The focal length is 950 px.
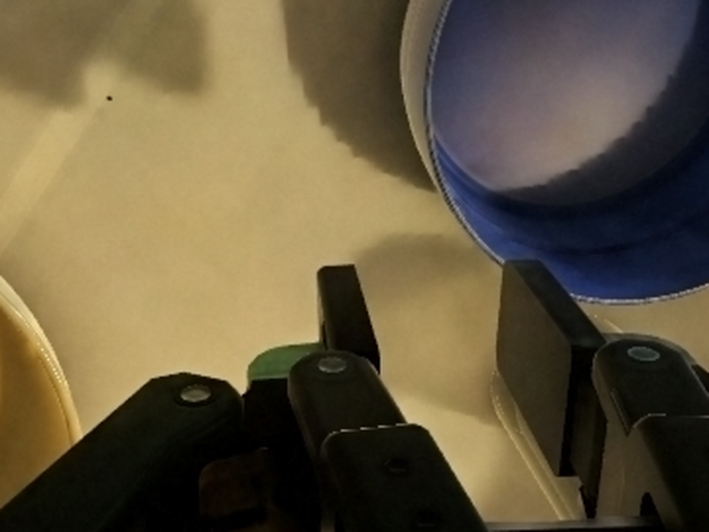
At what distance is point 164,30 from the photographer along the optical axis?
0.794 feet

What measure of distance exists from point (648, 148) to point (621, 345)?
15.6cm

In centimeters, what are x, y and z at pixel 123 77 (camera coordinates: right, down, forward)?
(-6.1, -5.0, 24.4)

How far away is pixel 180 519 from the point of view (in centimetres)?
11.8

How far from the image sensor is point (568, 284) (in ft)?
0.78

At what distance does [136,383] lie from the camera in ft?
0.91

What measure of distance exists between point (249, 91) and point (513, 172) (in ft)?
0.25

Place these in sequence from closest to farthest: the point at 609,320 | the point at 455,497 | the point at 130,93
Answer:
the point at 455,497
the point at 130,93
the point at 609,320

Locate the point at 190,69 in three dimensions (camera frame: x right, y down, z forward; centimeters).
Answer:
(-4.3, -5.2, 24.7)

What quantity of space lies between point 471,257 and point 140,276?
96 mm

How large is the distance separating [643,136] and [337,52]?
89 millimetres

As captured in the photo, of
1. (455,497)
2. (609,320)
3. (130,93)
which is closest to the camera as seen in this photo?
(455,497)

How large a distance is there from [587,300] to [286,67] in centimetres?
9.7

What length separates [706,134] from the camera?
0.27m

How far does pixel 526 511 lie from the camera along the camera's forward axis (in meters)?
0.32

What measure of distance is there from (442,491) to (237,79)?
178 mm

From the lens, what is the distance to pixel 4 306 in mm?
206

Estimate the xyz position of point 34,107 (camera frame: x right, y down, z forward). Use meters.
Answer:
(-0.084, -0.042, 0.241)

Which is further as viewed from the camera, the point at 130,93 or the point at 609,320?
the point at 609,320

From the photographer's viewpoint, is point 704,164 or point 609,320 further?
point 609,320

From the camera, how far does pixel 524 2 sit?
0.25 m

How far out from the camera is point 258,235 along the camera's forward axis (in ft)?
0.88
